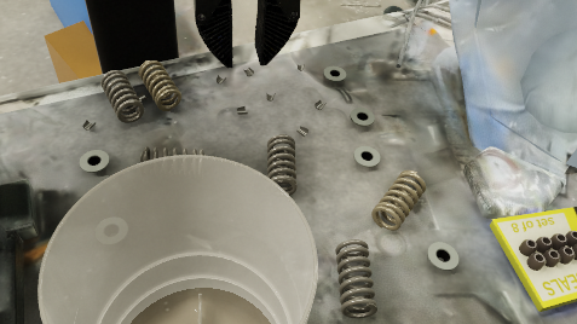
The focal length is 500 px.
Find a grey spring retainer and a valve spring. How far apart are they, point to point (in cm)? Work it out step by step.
Grey spring retainer: pixel (99, 161), depth ≈ 44.2 cm
Valve spring: pixel (111, 98), depth ≈ 48.0 cm
Offset in the image plane ≈ 5.9 cm
Depth offset = 48.0 - 44.2 = 3.8 cm
Straight-line distance = sqrt(offset in the image plane^2 + depth offset^2) = sqrt(5.9^2 + 3.8^2) = 7.0 cm
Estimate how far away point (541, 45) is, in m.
0.469
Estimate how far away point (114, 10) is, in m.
0.855
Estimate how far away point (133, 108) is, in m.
0.487
